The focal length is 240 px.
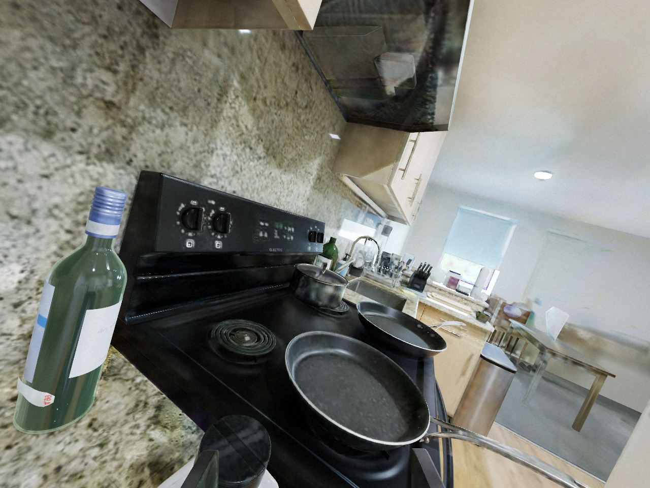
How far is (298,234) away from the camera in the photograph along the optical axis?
0.901 m

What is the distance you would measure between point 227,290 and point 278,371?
29.3 cm

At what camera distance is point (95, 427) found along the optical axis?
1.050 feet

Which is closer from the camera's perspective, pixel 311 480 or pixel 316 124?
pixel 311 480

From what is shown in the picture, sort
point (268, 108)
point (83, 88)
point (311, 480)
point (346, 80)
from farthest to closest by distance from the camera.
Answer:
1. point (346, 80)
2. point (268, 108)
3. point (83, 88)
4. point (311, 480)

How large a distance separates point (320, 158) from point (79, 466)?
1.009m

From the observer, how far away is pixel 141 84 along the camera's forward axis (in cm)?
41.9

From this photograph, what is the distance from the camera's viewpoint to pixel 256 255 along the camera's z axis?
0.752m

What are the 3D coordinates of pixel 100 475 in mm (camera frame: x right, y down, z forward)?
(-257, 265, 276)

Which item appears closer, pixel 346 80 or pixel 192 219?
pixel 192 219

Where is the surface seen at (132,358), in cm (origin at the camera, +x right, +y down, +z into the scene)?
(-35.1, 20.8, 43.9)

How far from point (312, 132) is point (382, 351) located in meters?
0.794

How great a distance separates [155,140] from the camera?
0.465m

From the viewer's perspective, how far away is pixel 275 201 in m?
0.860

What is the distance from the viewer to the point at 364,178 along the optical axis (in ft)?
3.552

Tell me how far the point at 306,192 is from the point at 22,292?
81.0 cm

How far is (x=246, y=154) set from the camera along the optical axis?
67.1 cm
